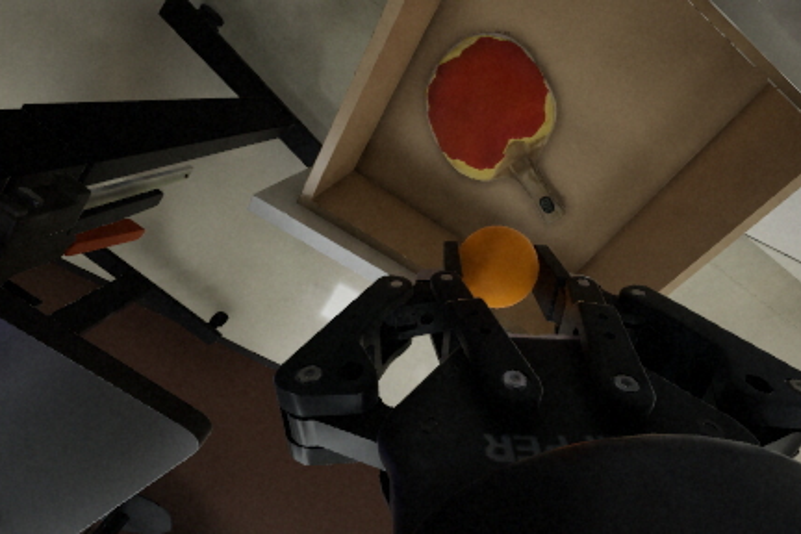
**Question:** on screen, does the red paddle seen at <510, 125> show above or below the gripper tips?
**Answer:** above

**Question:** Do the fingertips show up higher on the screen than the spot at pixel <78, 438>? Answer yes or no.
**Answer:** yes

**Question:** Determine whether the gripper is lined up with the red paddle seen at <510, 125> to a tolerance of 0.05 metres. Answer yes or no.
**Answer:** no

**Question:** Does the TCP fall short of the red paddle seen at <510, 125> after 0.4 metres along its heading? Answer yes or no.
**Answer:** no

